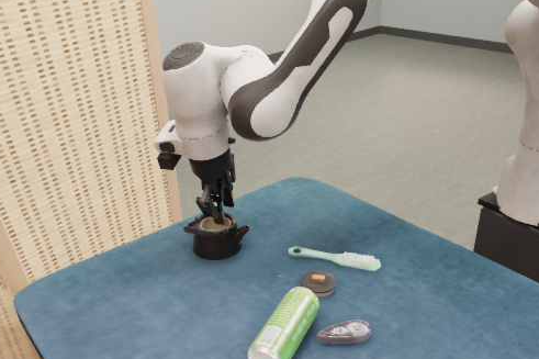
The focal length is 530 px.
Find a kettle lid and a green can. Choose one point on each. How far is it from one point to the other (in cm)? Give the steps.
Kettle lid: pixel (322, 282), depth ~ 87.5 cm
Green can: pixel (288, 313), depth ~ 75.7 cm
Gap in the image plane ~ 7.8 cm
Depth gap = 87.5 - 75.7 = 11.8 cm
Total distance = sqrt(gap in the image plane**2 + depth gap**2) = sqrt(7.8**2 + 11.8**2) = 14.1 cm
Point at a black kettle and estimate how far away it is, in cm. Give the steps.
Pixel: (209, 238)
Edge pixels: (192, 240), (246, 232)
Span in pixels = sqrt((246 - 192)**2 + (240 - 232)**2) = 55 px
True span ~ 10.5 cm
Depth = focal length * true span / span in pixels = 530 * 10.5 / 55 = 101.2 cm
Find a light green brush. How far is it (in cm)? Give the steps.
Pixel: (369, 266)
Edge pixels: (287, 250), (380, 264)
Span in pixels = sqrt((380 - 287)**2 + (264 - 250)**2) = 94 px
True span ~ 16.6 cm
Depth = focal length * true span / span in pixels = 530 * 16.6 / 94 = 93.6 cm
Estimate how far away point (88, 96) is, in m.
1.429
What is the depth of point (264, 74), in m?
0.745
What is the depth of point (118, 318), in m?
0.861
